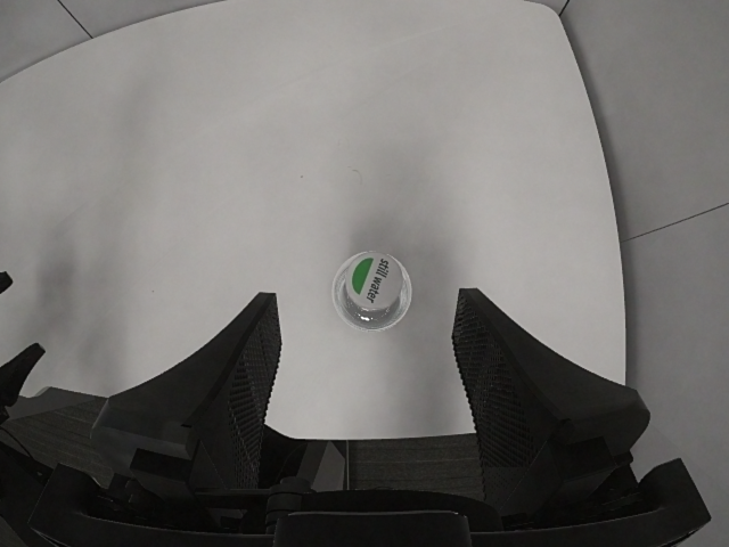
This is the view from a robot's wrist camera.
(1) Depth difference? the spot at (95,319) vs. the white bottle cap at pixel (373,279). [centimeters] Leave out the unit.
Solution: 17.6
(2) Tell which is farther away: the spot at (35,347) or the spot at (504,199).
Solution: spot at (504,199)
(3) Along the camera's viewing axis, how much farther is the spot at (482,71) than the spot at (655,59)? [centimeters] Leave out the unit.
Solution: 12.9
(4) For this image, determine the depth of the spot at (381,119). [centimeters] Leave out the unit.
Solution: 39.7
